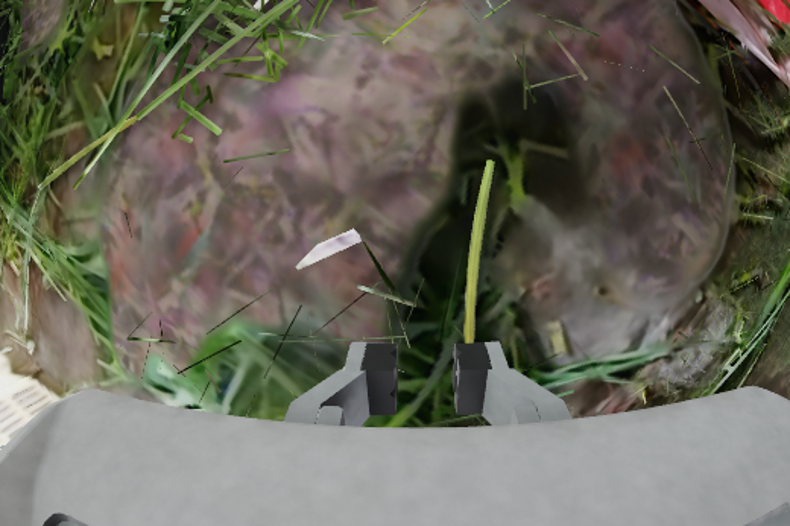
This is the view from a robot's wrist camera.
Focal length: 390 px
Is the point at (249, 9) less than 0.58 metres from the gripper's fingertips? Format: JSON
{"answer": true}
